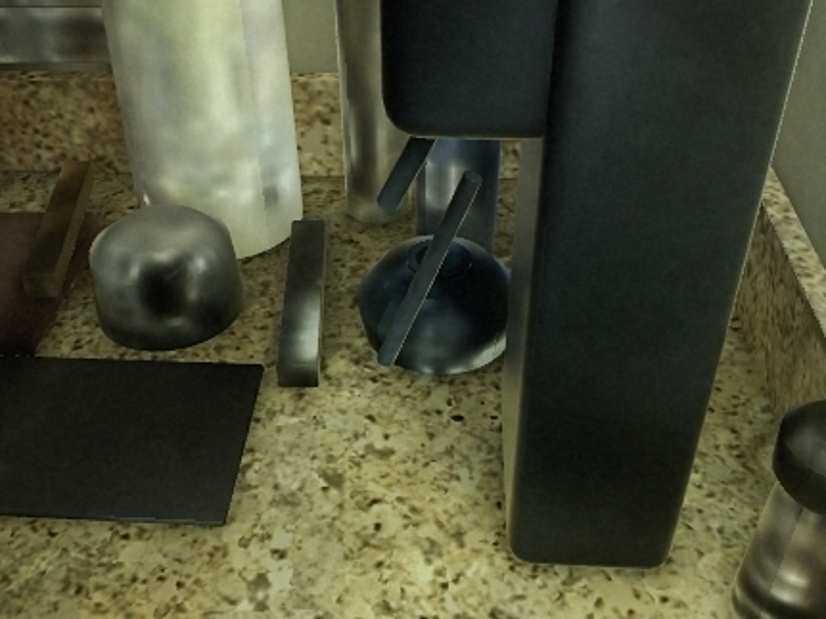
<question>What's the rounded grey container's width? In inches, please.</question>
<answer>4.4 inches.</answer>
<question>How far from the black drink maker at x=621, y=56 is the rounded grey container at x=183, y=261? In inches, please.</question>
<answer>16.6 inches.</answer>
